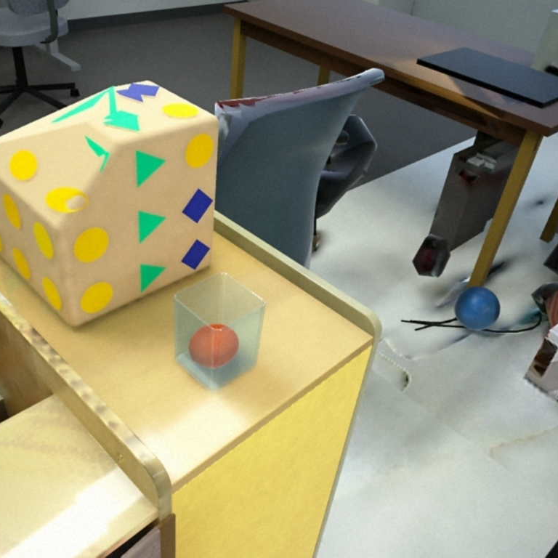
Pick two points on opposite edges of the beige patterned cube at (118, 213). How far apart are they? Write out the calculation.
Real span ≈ 19.8 cm
Opposite edges: (70, 105), (153, 291)
Span in the image = √((153 - 70)² + (291 - 105)²) = 204 px
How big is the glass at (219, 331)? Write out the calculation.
Real span ≈ 10.5 cm
Opposite edges: (219, 272), (219, 390)
Span in the image = 390 - 272 = 118 px
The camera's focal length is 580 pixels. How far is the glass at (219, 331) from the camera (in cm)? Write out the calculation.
Distance from the camera = focal length · real span / span in the image = 580 · 10.5 / 118 = 51.6 cm
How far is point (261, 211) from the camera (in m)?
1.24
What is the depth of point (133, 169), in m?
0.52
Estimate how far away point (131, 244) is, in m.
0.56
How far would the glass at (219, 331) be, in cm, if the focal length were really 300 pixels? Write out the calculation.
Distance from the camera = focal length · real span / span in the image = 300 · 10.5 / 118 = 26.7 cm
